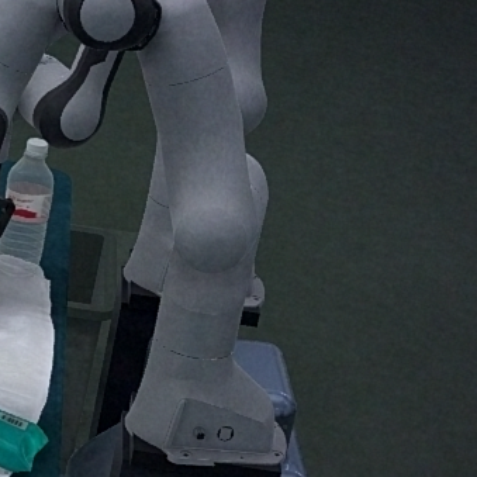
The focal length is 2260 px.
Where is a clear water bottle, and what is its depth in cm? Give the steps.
Location: (33, 183)
Edges: (16, 277), (35, 153)
Apparent span = √((35 - 16)² + (277 - 153)²) = 125 px
Real span ≈ 20.0 cm
Depth = focal length × real span / apparent span = 2260 × 20.0 / 125 = 361.6 cm
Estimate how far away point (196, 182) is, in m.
2.879
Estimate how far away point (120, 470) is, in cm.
307.3
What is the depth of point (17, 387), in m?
3.180
